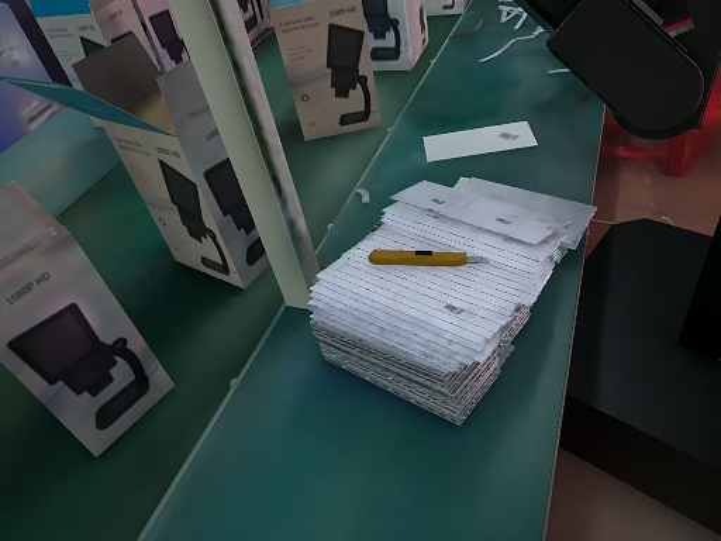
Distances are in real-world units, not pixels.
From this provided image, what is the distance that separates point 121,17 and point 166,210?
1.912ft

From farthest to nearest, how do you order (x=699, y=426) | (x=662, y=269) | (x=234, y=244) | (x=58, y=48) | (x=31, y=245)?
(x=662, y=269)
(x=58, y=48)
(x=699, y=426)
(x=234, y=244)
(x=31, y=245)

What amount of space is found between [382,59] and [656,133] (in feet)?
2.335

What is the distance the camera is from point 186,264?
0.810 m

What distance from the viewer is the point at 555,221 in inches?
25.32

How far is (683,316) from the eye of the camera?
1194 mm

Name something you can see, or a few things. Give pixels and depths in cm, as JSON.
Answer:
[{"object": "red stool", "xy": [678, 152], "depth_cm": 187.4}, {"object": "box", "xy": [320, 78], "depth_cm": 94.8}]

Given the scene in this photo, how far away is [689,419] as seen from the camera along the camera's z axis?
3.363 feet

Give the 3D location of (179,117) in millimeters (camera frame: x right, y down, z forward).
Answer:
(-193, -163, 587)

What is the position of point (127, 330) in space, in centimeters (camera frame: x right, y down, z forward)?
(-24.2, 6.2, 57.1)

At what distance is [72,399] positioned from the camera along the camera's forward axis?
0.547 metres

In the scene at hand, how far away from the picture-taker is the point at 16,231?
0.452 metres

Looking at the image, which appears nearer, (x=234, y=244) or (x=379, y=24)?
(x=234, y=244)

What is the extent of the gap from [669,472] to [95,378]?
102.4cm

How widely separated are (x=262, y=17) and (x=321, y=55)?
0.688m

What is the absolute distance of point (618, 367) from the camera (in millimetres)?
1131

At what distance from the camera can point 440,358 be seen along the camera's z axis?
1.616 ft

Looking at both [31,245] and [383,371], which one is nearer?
[31,245]
